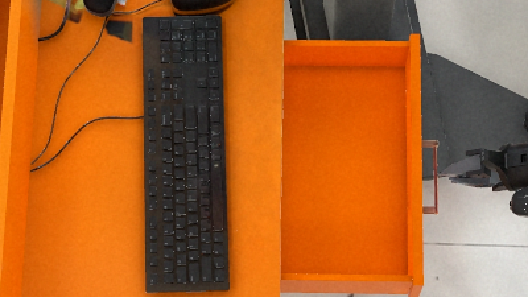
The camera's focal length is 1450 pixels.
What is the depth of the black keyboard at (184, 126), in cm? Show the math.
Real size ≈ 44.1 cm
Endpoints: (183, 15), (187, 291)
Size in the image = √((187 - 183)² + (291 - 15)²) = 276 px
Distance = focal length · real size / size in the image = 1450 · 44.1 / 276 = 231.7 cm
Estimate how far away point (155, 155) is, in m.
2.239
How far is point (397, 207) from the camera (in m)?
2.351
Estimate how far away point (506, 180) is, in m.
2.172
